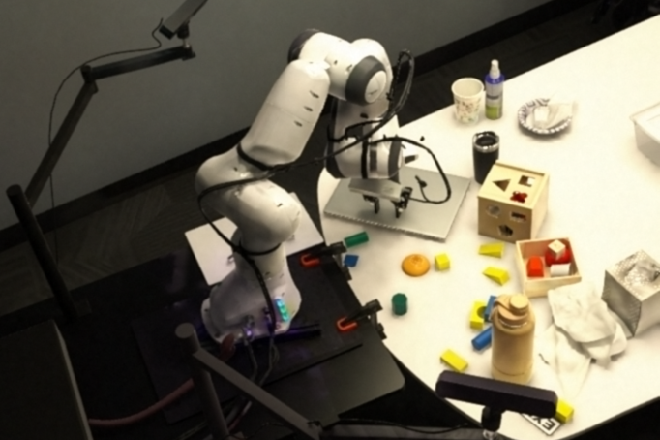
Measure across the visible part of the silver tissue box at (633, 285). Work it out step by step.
True span ≈ 16.9 cm
Edge pixels: (619, 261), (655, 324)
Span in the image = √((655 − 619)² + (324 − 261)²) = 73 px
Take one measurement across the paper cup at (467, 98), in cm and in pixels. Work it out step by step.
True span ≈ 13.2 cm
Edge pixels: (467, 78), (467, 125)
Span in the image = 125 − 78 = 47 px
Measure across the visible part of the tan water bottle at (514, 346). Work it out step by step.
True span ≈ 9.0 cm
Edge pixels: (491, 345), (534, 347)
Span in the image = √((534 − 491)² + (347 − 345)²) = 43 px
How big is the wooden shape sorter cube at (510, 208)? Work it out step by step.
True span ≈ 19.5 cm
Edge pixels: (503, 241), (520, 165)
Span in the image = √((520 − 503)² + (241 − 165)²) = 78 px
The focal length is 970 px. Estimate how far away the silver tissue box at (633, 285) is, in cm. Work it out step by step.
Distance = focal length × true span / span in the image = 970 × 16.9 / 73 = 224.6 cm
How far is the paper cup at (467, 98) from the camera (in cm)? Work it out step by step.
Distance = focal length × true span / span in the image = 970 × 13.2 / 47 = 272.4 cm
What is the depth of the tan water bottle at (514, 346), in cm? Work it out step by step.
Distance = focal length × true span / span in the image = 970 × 9.0 / 43 = 203.0 cm
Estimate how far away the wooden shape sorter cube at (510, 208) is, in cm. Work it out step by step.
Distance = focal length × true span / span in the image = 970 × 19.5 / 78 = 242.5 cm
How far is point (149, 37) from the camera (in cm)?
341.9
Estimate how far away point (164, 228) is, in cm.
366.8
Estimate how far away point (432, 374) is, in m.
2.21
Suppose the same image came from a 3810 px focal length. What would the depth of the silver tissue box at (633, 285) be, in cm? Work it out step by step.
Distance = focal length × true span / span in the image = 3810 × 16.9 / 73 = 882.0 cm
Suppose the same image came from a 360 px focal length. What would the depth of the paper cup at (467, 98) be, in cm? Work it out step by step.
Distance = focal length × true span / span in the image = 360 × 13.2 / 47 = 101.1 cm
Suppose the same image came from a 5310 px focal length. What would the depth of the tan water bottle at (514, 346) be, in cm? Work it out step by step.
Distance = focal length × true span / span in the image = 5310 × 9.0 / 43 = 1111.4 cm
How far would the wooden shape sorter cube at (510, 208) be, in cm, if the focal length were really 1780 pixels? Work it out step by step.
Distance = focal length × true span / span in the image = 1780 × 19.5 / 78 = 445.0 cm
